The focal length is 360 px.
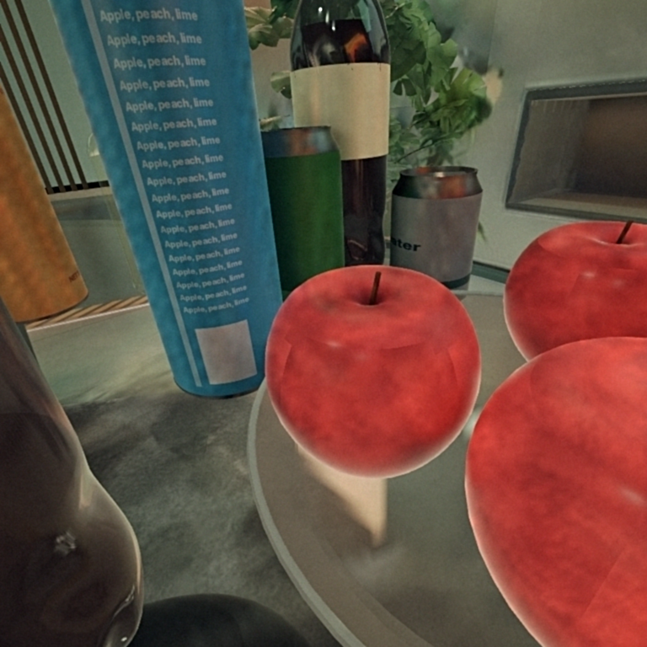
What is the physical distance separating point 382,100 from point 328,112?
0.04 m

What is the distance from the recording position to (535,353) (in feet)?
0.54

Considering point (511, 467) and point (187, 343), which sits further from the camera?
point (187, 343)

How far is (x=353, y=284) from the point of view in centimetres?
12.8

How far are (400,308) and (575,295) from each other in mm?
83

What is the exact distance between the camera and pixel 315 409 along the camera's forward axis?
10.4 cm

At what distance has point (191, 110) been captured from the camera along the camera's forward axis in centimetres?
12.8

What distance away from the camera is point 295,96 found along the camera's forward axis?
0.23 meters

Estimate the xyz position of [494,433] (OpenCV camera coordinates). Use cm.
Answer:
(3.8, 2.5, 8.2)

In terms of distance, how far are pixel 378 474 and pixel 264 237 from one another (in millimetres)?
112

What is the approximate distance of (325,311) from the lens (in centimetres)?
10.9

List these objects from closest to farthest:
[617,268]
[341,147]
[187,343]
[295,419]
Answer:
[295,419], [617,268], [187,343], [341,147]

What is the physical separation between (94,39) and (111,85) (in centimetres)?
1.3

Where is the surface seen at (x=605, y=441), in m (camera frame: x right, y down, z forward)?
(0.048, 0.020, 0.062)

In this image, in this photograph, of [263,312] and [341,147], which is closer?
[263,312]

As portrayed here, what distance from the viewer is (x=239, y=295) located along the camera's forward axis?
0.17m

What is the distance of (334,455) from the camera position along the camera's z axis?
110mm

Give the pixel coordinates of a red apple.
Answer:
[398, 356]
